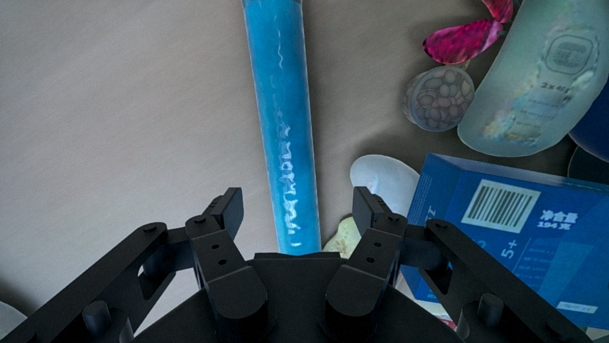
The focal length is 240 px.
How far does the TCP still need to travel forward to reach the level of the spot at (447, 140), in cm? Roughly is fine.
About 10 centimeters.
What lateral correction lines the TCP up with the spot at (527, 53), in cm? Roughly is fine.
17 centimeters right.
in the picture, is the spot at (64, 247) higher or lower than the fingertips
Lower.
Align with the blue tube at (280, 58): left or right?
Left.
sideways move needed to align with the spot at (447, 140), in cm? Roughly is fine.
15 centimeters right.
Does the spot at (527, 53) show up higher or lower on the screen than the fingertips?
Higher.
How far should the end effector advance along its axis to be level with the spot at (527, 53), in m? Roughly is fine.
About 0.05 meters.
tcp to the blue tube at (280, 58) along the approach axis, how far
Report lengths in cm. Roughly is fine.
About 6 centimeters.
